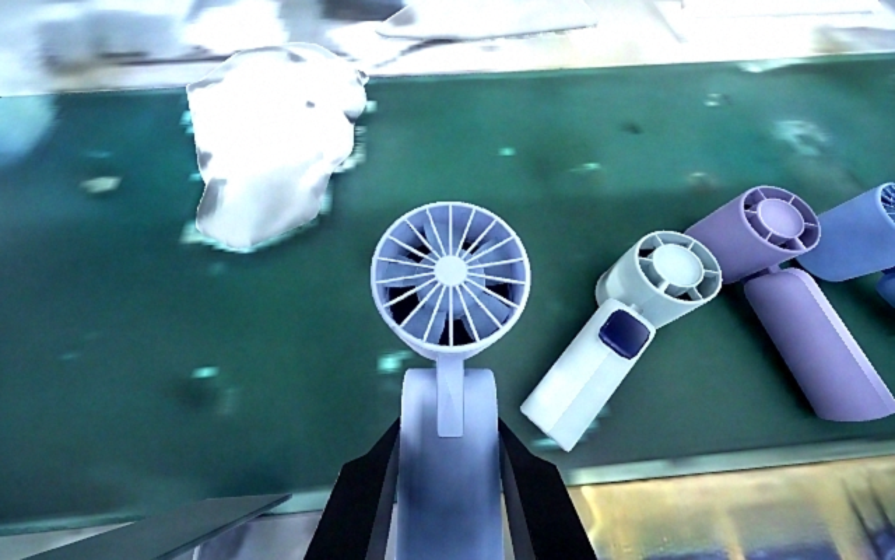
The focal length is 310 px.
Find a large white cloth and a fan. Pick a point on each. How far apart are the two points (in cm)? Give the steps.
Large white cloth: pixel (284, 168), depth ≈ 27.1 cm
Fan: pixel (432, 262), depth ≈ 10.6 cm
Offset in the image plane ≈ 16.3 cm
Depth offset = 27.1 − 10.6 = 16.5 cm
Straight-line distance = √(offset in the image plane² + depth offset²) = √(16.3² + 16.5²) = 23.2 cm
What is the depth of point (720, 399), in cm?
21.3
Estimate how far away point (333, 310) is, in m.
0.239
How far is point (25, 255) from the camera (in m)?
0.258
